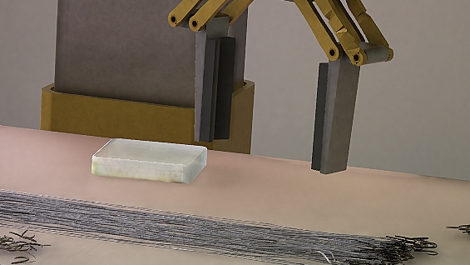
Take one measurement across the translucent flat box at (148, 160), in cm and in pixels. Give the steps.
Physical size ≈ 8.6 cm
Edges: (93, 155), (204, 166)
Size in the image = √((204 − 93)² + (166 − 155)²) = 112 px
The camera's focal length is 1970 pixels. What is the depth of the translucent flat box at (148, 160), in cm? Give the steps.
Depth = focal length × physical size / size in the image = 1970 × 8.6 / 112 = 151.3 cm
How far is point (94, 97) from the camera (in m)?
1.721
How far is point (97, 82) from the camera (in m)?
1.725
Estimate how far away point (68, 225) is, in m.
1.297
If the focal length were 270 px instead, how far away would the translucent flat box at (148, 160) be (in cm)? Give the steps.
Depth = focal length × physical size / size in the image = 270 × 8.6 / 112 = 20.7 cm
